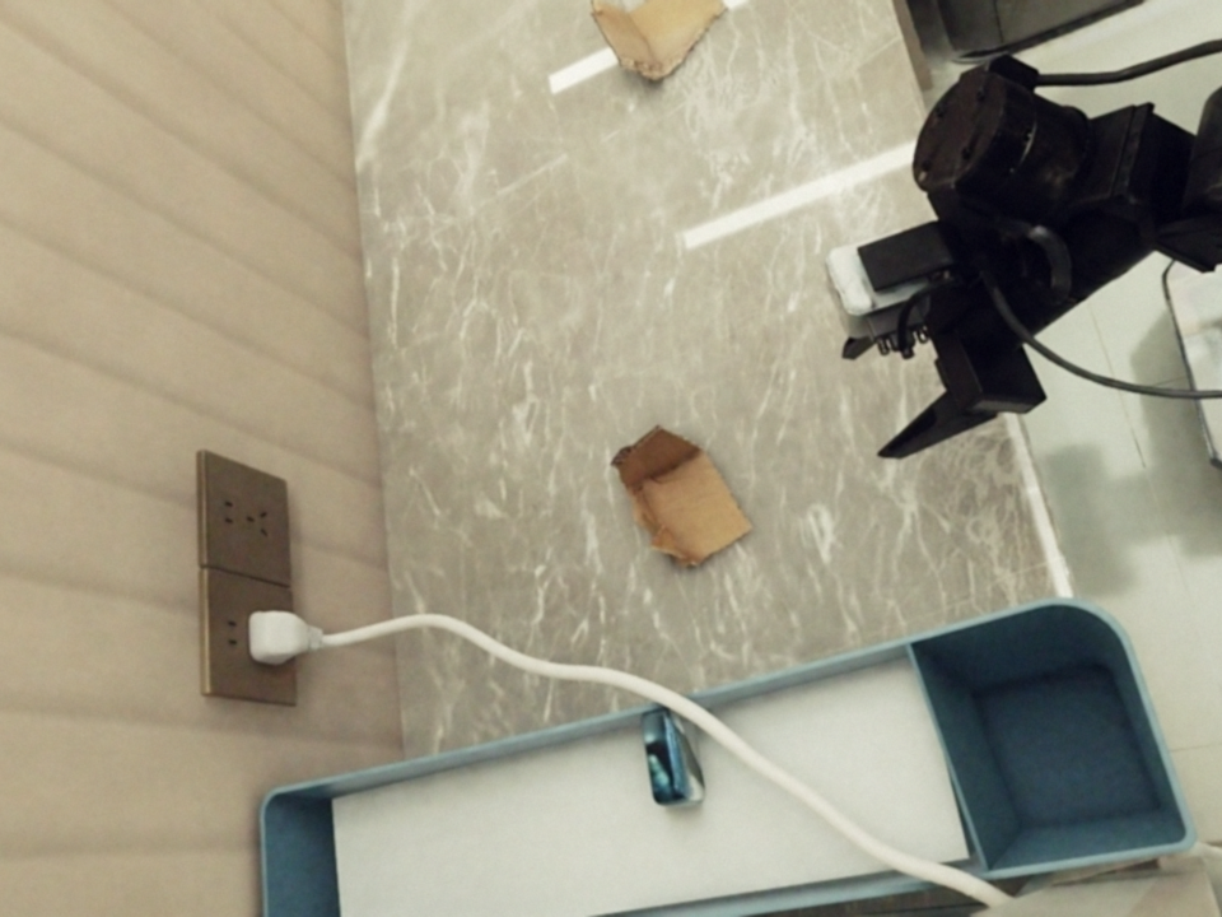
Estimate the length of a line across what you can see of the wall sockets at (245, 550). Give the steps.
Physical span ≈ 17.2 cm
Edges: (243, 463), (249, 701)
Span in the image = √((249 - 243)² + (701 - 463)²) = 238 px
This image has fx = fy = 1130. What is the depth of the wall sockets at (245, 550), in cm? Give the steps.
Depth = focal length × physical span / span in the image = 1130 × 17.2 / 238 = 81.7 cm
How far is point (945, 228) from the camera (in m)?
0.549
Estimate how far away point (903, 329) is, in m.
0.527
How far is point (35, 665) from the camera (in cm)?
63.3
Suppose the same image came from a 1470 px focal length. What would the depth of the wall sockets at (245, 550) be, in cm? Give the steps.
Depth = focal length × physical span / span in the image = 1470 × 17.2 / 238 = 106.2 cm
